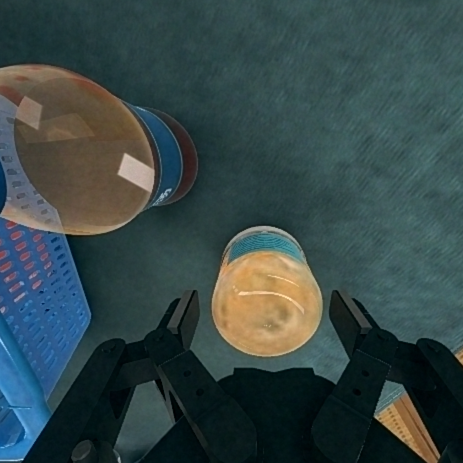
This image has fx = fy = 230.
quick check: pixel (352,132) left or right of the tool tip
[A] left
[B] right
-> B
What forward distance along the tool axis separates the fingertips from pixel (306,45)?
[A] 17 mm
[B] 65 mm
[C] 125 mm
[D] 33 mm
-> B
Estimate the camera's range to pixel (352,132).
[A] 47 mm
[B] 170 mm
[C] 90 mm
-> B
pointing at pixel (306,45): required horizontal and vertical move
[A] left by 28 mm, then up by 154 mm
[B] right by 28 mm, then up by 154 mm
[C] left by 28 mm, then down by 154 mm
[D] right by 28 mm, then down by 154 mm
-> B
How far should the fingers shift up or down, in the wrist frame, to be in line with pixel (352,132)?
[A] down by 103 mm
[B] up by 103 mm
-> B
